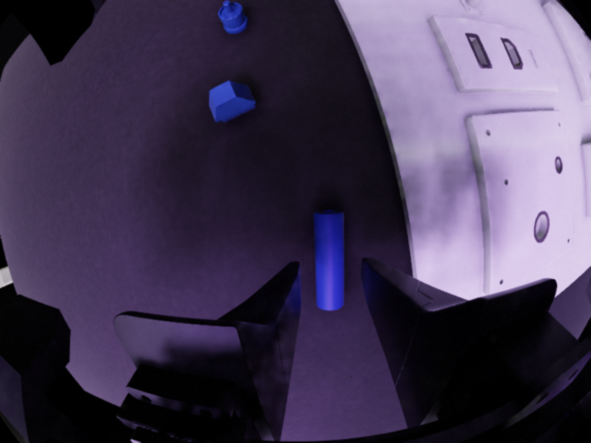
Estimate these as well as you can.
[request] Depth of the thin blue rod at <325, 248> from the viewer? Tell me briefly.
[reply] Estimated at 11.2cm.
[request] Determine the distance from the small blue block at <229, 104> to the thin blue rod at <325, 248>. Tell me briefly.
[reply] Approximately 7.8cm.
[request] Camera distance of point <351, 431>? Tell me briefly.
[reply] Roughly 15.2cm from the viewpoint.
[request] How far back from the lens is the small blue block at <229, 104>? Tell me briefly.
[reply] The camera is 9.5cm from the small blue block at <229, 104>.
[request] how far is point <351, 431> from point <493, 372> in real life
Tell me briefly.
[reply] 19.6cm or so.
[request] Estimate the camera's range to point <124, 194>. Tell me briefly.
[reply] 12.5cm or so.
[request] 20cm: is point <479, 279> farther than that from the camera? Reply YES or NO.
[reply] NO
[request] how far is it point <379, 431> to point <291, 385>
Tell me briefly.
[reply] 10.9cm
